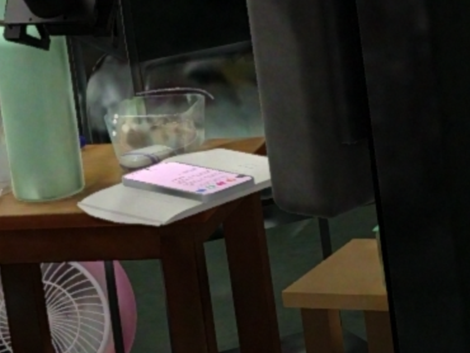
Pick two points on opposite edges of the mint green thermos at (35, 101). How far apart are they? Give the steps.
Physical size: about 8.2 cm
Edge pixels: (1, 106), (73, 96)
Size in pixels = sqrt((73 - 1)^2 + (106 - 96)^2) = 73 px
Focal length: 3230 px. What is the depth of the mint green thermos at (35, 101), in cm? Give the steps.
Depth = focal length * physical size / size in pixels = 3230 * 8.2 / 73 = 362.8 cm
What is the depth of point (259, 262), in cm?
379.0
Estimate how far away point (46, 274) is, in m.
4.32
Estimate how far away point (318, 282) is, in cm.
387.0
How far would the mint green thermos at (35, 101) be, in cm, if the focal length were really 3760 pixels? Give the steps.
Depth = focal length * physical size / size in pixels = 3760 * 8.2 / 73 = 422.4 cm
